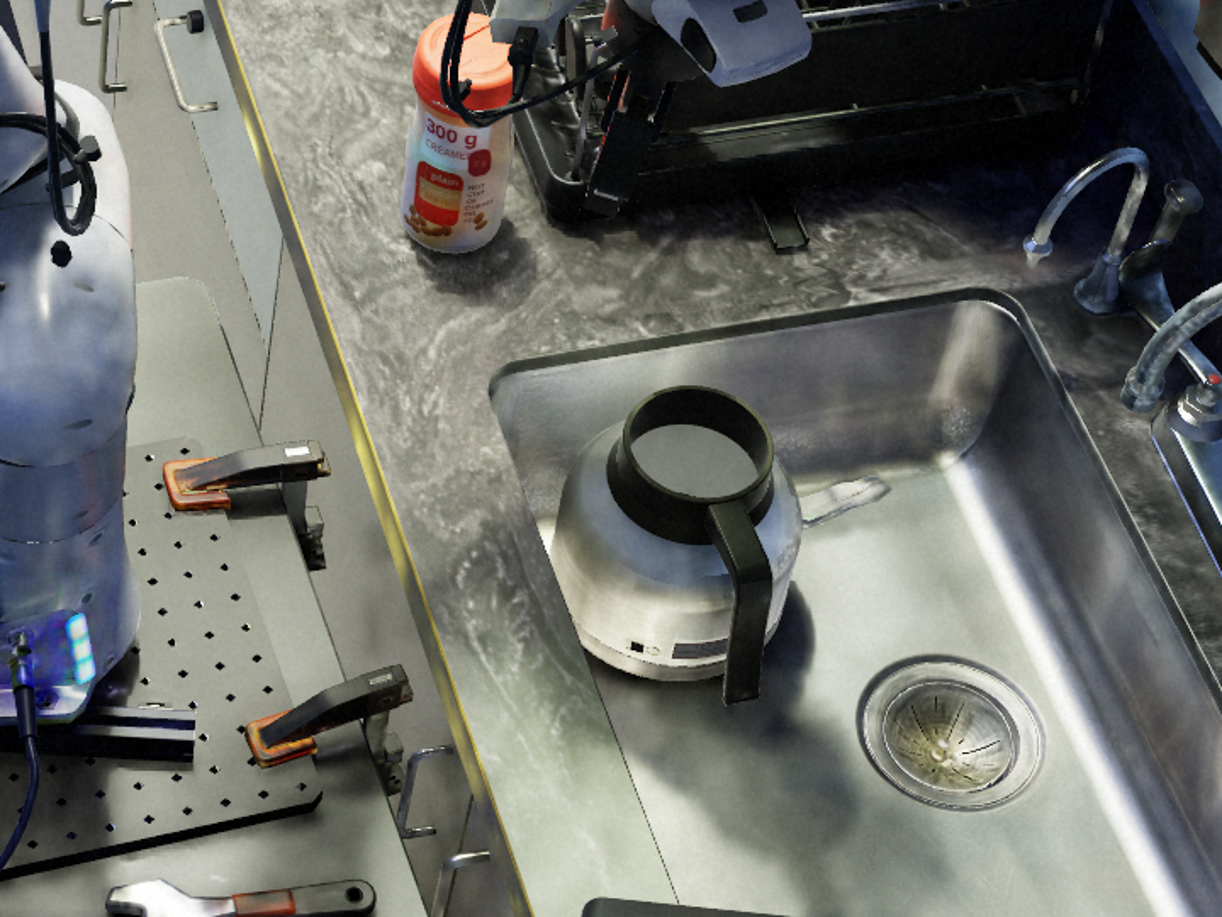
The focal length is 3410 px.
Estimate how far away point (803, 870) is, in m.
2.231
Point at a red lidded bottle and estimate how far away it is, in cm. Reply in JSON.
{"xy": [440, 153], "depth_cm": 230.5}
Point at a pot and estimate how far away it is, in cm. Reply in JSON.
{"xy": [645, 510], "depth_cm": 224.4}
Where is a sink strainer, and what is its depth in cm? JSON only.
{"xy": [952, 759], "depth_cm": 232.9}
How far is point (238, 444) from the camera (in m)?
2.376
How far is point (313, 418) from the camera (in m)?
2.472
